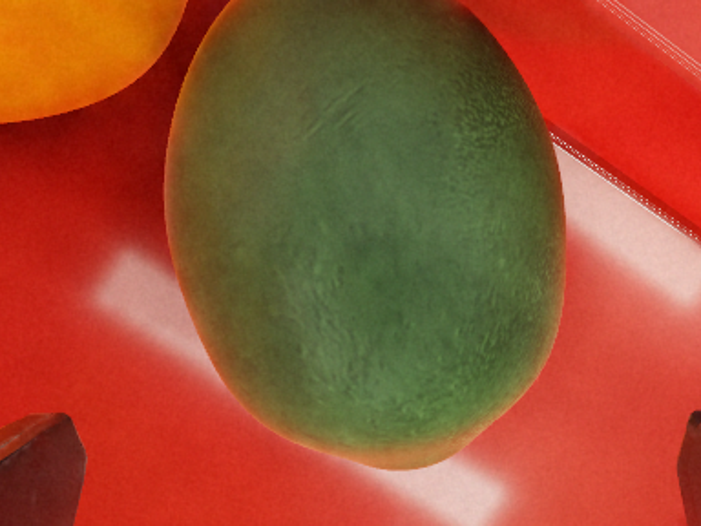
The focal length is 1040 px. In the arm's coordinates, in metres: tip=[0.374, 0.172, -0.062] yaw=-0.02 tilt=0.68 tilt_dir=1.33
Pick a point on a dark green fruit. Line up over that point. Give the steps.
Dark green fruit: pixel (369, 256)
Where the gripper would land: (372, 377)
Error right in the picture ≈ 0.000 m
Error up in the picture ≈ 0.019 m
Picture right, in the arm's axes = (cos(yaw), sin(yaw)) = (cos(-0.02), sin(-0.02)) = (1.000, -0.020)
Picture up, in the arm's axes = (-sin(yaw), cos(yaw)) = (0.020, 1.000)
Move = error right · picture right + error up · picture up = 0.000 · (1.000, -0.020) + 0.019 · (0.020, 1.000) = (0.000, 0.019) m
Target = tip + move = (0.374, 0.172) + (0.000, 0.019) = (0.374, 0.191) m
Length of the move = √(0.000² + 0.019²) = 0.019 m
Lined up before the move (within 0.02 m)? 0.019 < 0.02, so yes
